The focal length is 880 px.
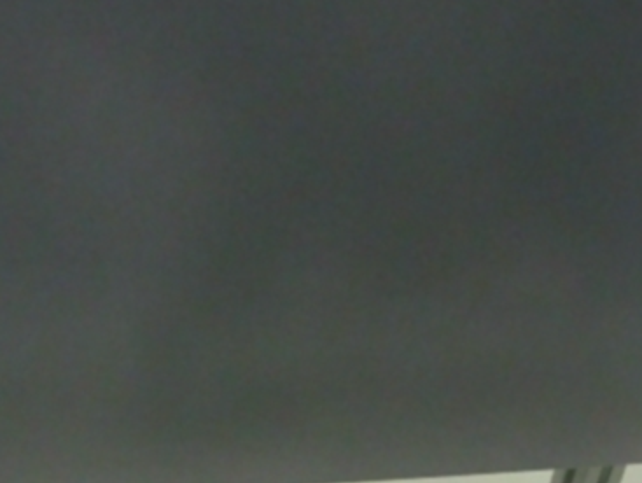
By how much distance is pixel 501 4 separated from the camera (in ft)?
1.764

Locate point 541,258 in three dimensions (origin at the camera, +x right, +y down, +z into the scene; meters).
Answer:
(0.155, 0.011, 0.639)

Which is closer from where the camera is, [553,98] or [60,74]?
[60,74]

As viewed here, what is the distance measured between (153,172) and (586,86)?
28.9 centimetres

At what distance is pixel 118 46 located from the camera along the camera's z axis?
47.1cm

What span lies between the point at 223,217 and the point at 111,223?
69 mm

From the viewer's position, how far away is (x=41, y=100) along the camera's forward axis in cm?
47.1

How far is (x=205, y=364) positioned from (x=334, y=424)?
116 mm

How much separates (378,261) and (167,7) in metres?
0.225

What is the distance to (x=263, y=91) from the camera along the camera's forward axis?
0.512 m

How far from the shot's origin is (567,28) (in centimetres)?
56.1

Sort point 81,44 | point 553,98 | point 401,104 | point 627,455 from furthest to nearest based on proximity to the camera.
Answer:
point 627,455 > point 553,98 > point 401,104 > point 81,44

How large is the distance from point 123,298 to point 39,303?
51mm

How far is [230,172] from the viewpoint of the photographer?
0.529 meters

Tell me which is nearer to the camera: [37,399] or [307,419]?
[37,399]

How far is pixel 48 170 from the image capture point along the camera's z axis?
491 mm

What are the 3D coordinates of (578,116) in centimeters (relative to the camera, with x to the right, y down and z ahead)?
(17.0, -8.4, 59.4)

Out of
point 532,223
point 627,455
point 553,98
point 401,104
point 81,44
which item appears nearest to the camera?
point 81,44

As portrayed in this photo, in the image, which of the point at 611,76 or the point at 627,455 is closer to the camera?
the point at 611,76

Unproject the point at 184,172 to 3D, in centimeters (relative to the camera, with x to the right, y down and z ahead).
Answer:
(-8.2, -4.1, 51.9)

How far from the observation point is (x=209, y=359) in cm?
58.8

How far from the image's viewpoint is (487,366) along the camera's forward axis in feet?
2.196

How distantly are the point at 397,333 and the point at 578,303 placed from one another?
0.467 ft
